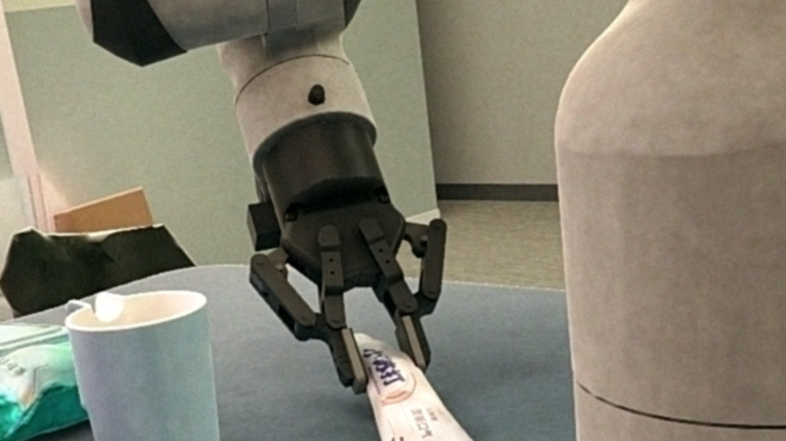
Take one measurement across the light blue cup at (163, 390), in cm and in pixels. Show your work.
Actual size ≈ 7.5 cm
Opposite edges: (81, 399), (214, 386)
Size in pixels = √((214 - 81)² + (399 - 386)²) = 134 px
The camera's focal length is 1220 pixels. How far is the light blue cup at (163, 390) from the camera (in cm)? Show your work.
Depth = focal length · actual size / size in pixels = 1220 · 7.5 / 134 = 68.3 cm
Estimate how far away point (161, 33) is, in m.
0.749
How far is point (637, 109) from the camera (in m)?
0.291
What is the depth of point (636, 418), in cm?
31.2
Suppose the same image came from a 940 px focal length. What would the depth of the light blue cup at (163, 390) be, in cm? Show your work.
Depth = focal length · actual size / size in pixels = 940 · 7.5 / 134 = 52.6 cm
